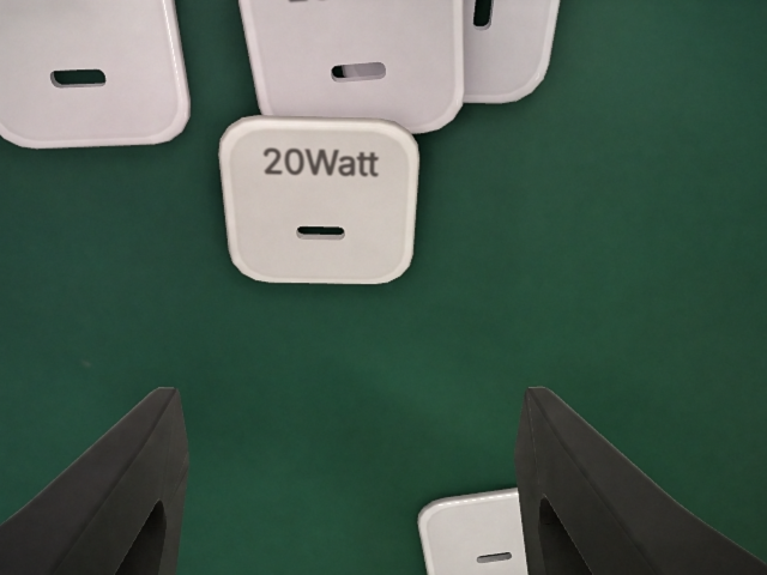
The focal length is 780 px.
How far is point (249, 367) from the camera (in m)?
0.150
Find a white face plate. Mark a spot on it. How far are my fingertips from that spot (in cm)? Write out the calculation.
Where the fingertips would meet: at (353, 419), depth ≈ 10.9 cm
White face plate: at (303, 185), depth ≈ 12.6 cm
Forward = object depth - fingertip depth = 12.6 - 10.9 = 1.7 cm
Right of the fingertips ≈ -0.9 cm
Down from the fingertips ≈ -3.5 cm
Distance = sqrt(forward^2 + right^2 + down^2) = sqrt(1.7^2 + (-0.9)^2 + (-3.5)^2) = 4.0 cm
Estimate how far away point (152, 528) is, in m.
0.097
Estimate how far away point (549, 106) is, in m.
0.125
